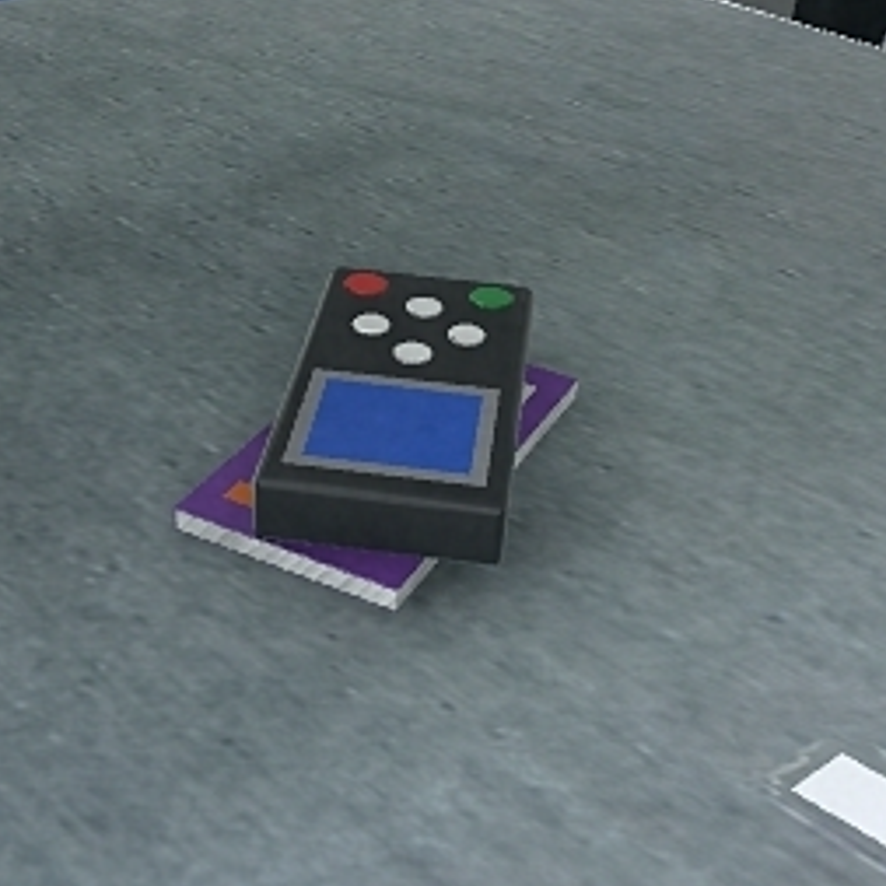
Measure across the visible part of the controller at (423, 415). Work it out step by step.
Real size ≈ 5.8 cm
Edges: (284, 399), (517, 427)
Size in pixels = sqrt((517 - 284)^2 + (427 - 399)^2) = 235 px
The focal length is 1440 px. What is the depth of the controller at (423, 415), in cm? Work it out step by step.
Depth = focal length * real size / size in pixels = 1440 * 5.8 / 235 = 35.5 cm
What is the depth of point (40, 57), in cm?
62.2
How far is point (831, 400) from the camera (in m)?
0.424
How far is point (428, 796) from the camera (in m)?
0.291
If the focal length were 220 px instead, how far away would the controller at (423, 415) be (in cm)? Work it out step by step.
Depth = focal length * real size / size in pixels = 220 * 5.8 / 235 = 5.4 cm
